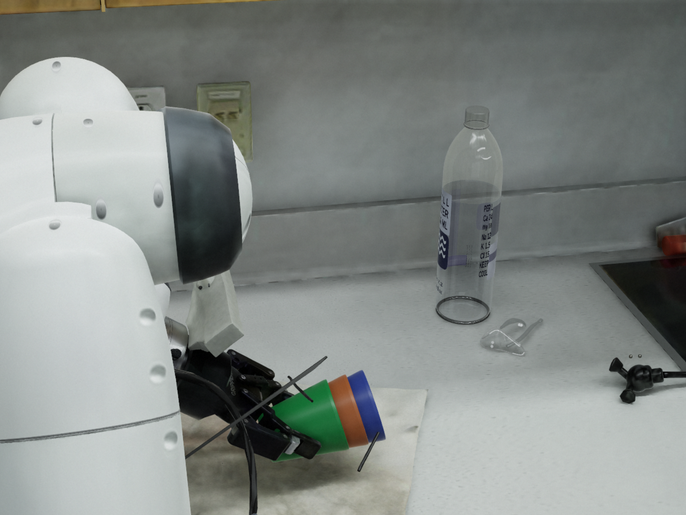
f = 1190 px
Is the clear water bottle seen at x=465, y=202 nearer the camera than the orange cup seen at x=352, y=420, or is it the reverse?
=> The orange cup
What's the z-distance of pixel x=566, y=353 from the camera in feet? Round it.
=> Around 5 ft
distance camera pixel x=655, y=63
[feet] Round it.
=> Around 6 ft
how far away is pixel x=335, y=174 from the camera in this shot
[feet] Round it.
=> Around 6 ft
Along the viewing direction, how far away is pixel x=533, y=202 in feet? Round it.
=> Around 6 ft
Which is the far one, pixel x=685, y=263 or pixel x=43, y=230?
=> Pixel x=685, y=263
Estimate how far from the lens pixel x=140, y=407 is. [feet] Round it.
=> Around 2 ft
